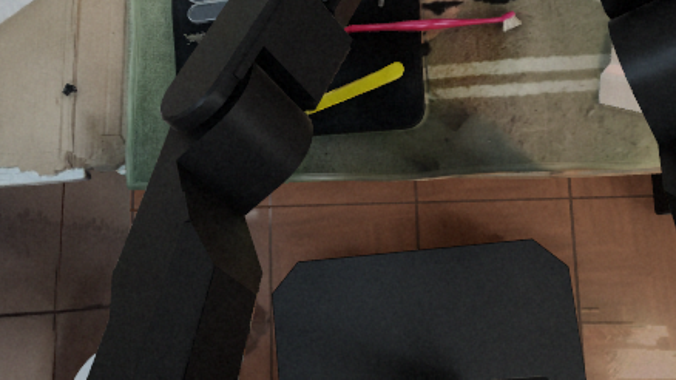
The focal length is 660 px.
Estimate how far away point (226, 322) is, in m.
0.439
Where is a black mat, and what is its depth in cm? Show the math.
Location: (385, 115)
Edge pixels: (361, 32), (368, 132)
Size in the image = sqrt((368 - 361)^2 + (132 - 32)^2) = 100 px
Actual size ≈ 12.5 cm
Depth = focal length * actual size / size in the image = 660 * 12.5 / 100 = 82.5 cm
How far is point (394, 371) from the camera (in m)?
1.329
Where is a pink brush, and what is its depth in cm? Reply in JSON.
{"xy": [408, 25], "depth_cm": 78.8}
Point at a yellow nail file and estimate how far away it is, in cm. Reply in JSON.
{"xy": [332, 99], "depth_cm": 79.6}
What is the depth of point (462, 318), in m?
1.326
